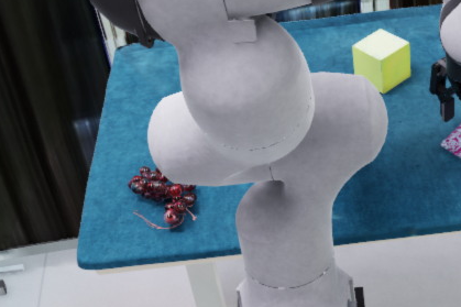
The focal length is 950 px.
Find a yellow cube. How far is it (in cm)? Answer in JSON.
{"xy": [387, 67], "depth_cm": 159.1}
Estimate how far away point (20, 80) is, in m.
2.058
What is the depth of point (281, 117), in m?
0.764
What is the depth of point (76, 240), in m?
2.374
